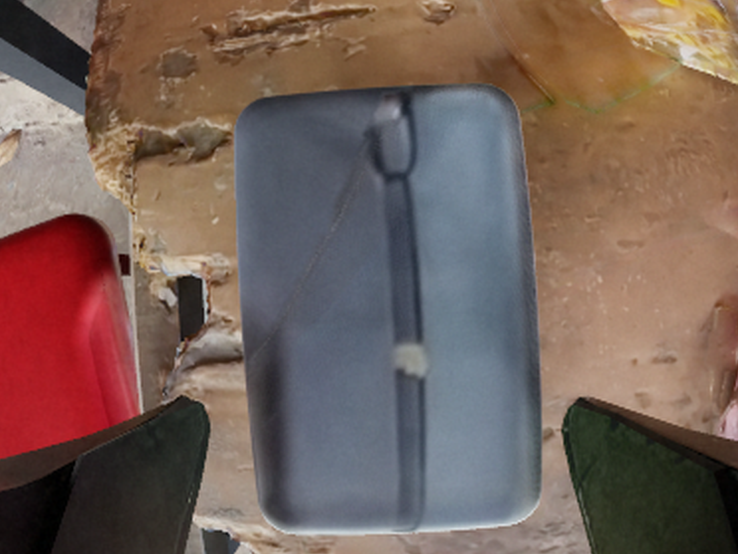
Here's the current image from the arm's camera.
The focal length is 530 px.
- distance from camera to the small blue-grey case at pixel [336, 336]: 12 centimetres
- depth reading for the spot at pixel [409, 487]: 12 centimetres
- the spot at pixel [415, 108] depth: 13 centimetres
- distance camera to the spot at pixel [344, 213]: 13 centimetres
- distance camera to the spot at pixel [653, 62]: 23 centimetres
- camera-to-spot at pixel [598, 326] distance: 22 centimetres
